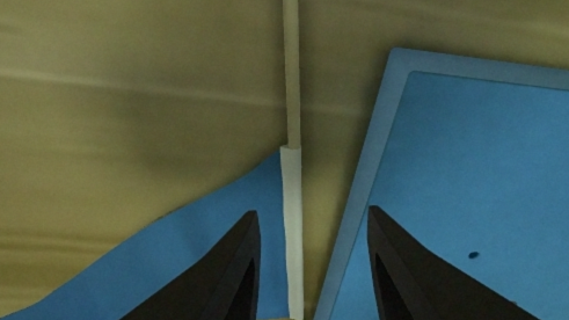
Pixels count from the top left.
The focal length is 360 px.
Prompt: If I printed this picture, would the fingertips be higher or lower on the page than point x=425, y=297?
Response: Higher.

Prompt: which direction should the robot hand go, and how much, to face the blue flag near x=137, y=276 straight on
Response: Left: 3.9 inches; down: 3.6 inches.

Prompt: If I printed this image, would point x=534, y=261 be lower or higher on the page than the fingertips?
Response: Lower.

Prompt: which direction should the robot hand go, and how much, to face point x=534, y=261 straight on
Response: Right: 4.4 inches; down: 2.3 inches.

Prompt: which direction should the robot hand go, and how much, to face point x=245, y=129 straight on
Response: Left: 1.2 inches; up: 0.2 inches.

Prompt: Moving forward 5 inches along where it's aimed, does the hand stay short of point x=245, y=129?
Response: Nope.

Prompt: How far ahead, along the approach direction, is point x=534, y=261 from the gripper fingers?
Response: Approximately 1.4 inches.

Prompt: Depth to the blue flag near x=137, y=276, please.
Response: Approximately 8.3 inches.

